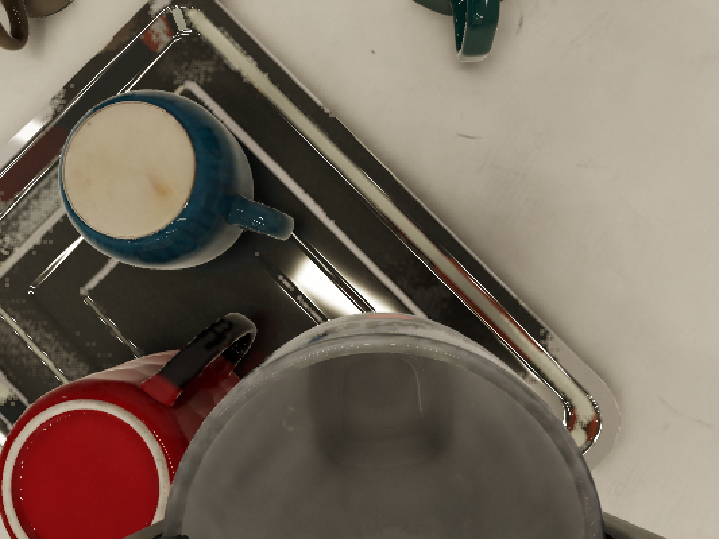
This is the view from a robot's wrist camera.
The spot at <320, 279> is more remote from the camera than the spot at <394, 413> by 131mm.
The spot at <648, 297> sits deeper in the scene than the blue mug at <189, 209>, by 41mm.
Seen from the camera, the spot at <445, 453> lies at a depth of 154mm.
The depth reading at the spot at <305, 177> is 298mm.
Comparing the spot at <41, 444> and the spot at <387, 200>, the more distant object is the spot at <387, 200>.
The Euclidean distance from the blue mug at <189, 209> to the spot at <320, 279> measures 86mm.
